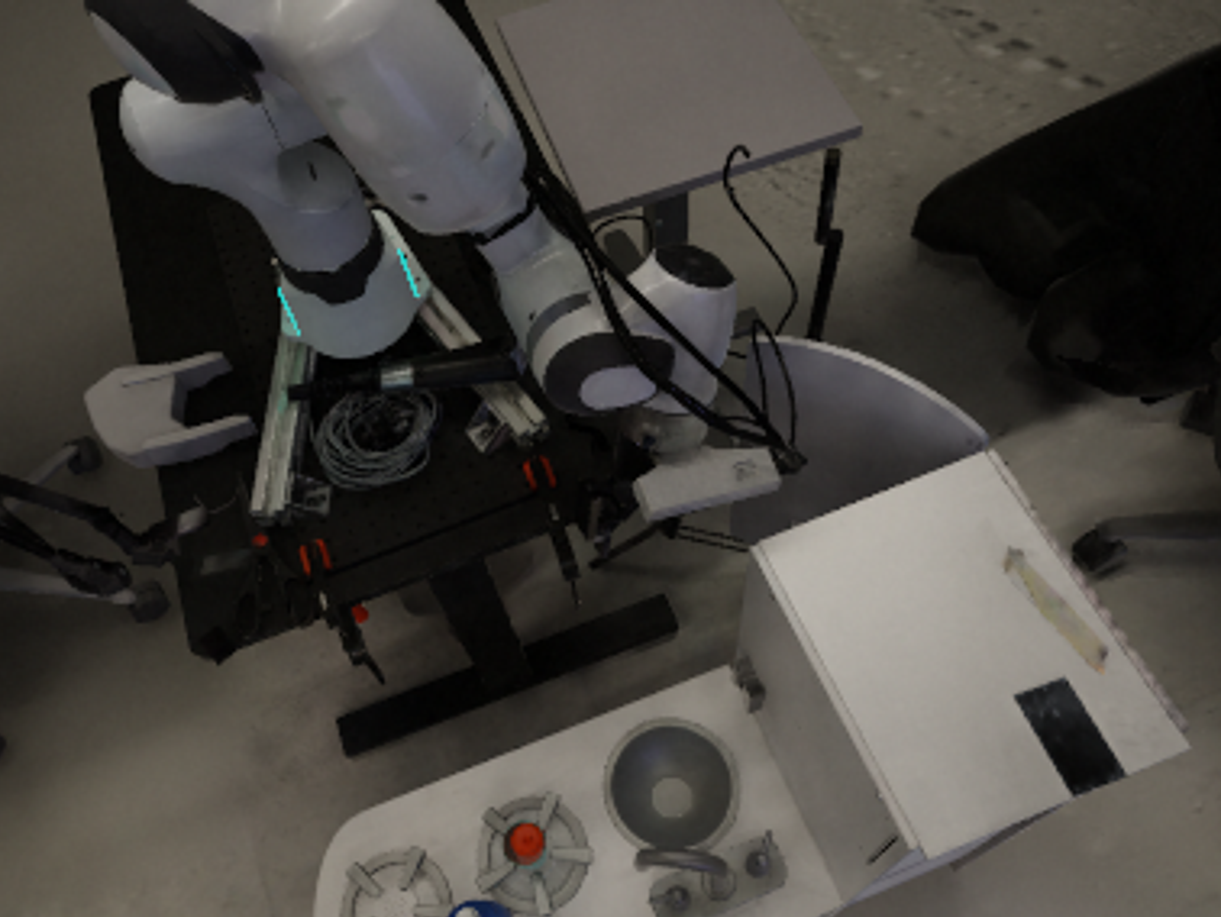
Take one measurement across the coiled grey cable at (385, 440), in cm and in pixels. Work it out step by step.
Real size: about 14.5 cm
Edges: (310, 440), (432, 440)
Apparent size = 432 - 310 = 122 px
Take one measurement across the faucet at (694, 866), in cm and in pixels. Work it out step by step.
Real size: about 9.8 cm
Edges: (636, 852), (729, 876)
Apparent size = sqrt((729 - 636)^2 + (876 - 852)^2) = 96 px
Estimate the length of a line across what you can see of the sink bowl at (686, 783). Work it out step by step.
Real size: about 16.1 cm
Edges: (604, 784), (739, 784)
Apparent size = 739 - 604 = 135 px
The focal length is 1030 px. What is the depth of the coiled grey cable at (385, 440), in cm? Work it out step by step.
Depth = focal length * real size / apparent size = 1030 * 14.5 / 122 = 122.4 cm
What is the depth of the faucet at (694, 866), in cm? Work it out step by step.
Depth = focal length * real size / apparent size = 1030 * 9.8 / 96 = 105.1 cm
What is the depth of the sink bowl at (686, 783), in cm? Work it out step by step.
Depth = focal length * real size / apparent size = 1030 * 16.1 / 135 = 122.8 cm
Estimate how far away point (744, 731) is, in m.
1.265
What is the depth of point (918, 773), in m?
0.858
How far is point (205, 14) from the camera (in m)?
0.601
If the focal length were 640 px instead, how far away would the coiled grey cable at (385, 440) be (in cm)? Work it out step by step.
Depth = focal length * real size / apparent size = 640 * 14.5 / 122 = 76.1 cm
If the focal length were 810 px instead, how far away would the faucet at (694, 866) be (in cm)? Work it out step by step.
Depth = focal length * real size / apparent size = 810 * 9.8 / 96 = 82.7 cm
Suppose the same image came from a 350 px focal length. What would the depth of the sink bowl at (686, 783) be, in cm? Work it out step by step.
Depth = focal length * real size / apparent size = 350 * 16.1 / 135 = 41.7 cm
